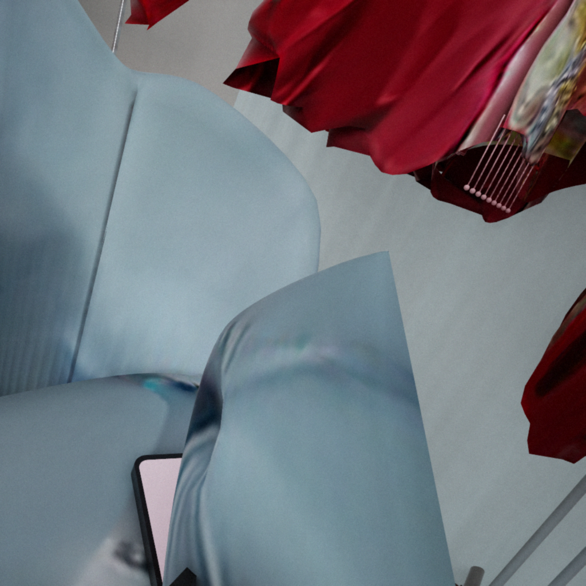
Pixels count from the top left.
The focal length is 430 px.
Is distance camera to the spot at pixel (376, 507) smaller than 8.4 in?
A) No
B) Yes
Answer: B)
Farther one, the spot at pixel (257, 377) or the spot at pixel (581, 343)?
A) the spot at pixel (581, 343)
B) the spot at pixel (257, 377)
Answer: A)
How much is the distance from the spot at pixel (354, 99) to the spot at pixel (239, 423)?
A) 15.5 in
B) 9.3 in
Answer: A)
